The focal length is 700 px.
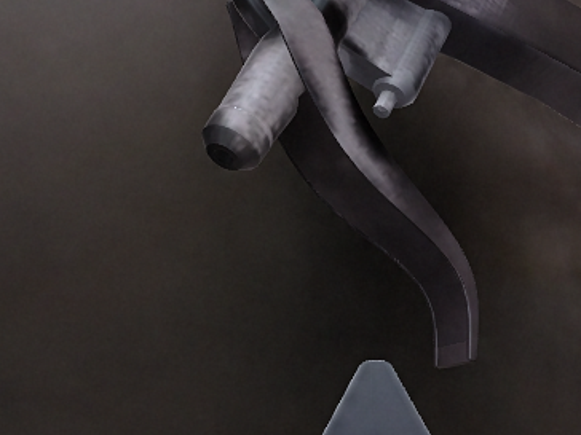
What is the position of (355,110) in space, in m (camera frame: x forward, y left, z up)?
(0.126, -0.012, 0.020)

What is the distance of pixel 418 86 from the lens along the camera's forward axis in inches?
5.59

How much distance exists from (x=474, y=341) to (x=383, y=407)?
4.1 centimetres

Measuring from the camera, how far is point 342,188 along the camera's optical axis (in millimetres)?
130

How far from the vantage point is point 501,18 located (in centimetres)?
15.3

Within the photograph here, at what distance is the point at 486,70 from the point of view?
0.545 ft

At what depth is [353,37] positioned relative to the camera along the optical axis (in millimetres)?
138

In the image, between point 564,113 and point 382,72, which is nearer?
point 382,72

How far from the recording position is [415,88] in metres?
0.14

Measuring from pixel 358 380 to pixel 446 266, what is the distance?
0.04m

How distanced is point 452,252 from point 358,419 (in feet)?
0.16

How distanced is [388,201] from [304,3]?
41mm

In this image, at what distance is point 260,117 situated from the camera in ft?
0.40

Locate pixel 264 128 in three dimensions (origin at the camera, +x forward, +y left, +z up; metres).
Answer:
(0.121, 0.004, 0.016)

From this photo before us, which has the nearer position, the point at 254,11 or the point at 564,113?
the point at 254,11

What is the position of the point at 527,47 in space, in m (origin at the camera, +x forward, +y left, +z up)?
(0.156, -0.055, 0.040)

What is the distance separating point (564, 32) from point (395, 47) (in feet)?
0.16

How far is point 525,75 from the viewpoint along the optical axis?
0.541ft

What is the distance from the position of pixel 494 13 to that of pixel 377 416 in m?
0.10

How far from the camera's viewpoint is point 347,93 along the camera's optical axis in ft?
0.42
